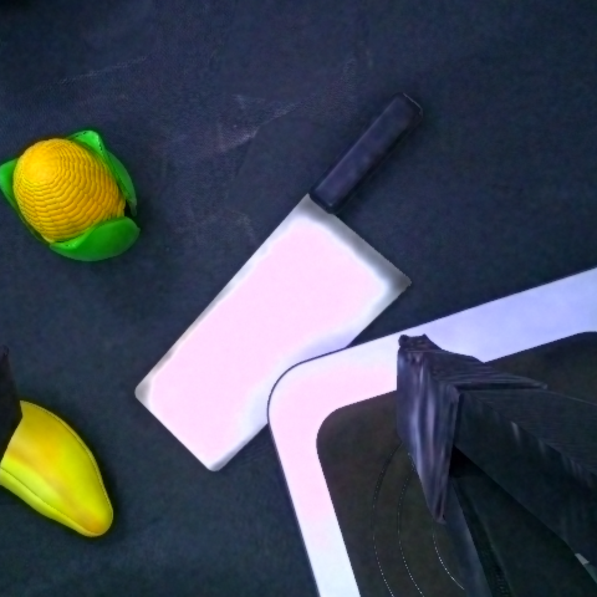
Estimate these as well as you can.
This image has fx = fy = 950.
How far forward, along the gripper's axis, is the white cleaver from the tips of the jaws? Answer in a sentence.
Answer:
The white cleaver is 197 mm ahead.
How far forward, along the gripper's axis, is the green husk leaf seen at (87, 136) from the tips of the jaws? Answer in a sentence.
Answer:
The green husk leaf seen at (87, 136) is 215 mm ahead.
How far forward, along the gripper's axis, is the surface at (15, 26) from the tips of the jaws? Answer in a sentence.
Answer:
The surface at (15, 26) is 323 mm ahead.
How far forward, along the gripper's axis, is the surface at (353, 508) from the tips of the jaws? Answer in a sentence.
Answer:
The surface at (353, 508) is 120 mm ahead.
Need the left-right offset of the green husk leaf seen at (87, 136) wrt the fingertips. Answer in a sentence.
Answer:
I'd say 52 mm left.
Move the end effector until it points at the surface at (353, 508) — how far in each direction, sideways and vertical? Answer in a sentence.
Answer:
Go 47 mm right and 144 mm down.
Within 50 mm, is the end effector aimed at the white cleaver? Write 1 for yes and 0 for no.
Answer:
0
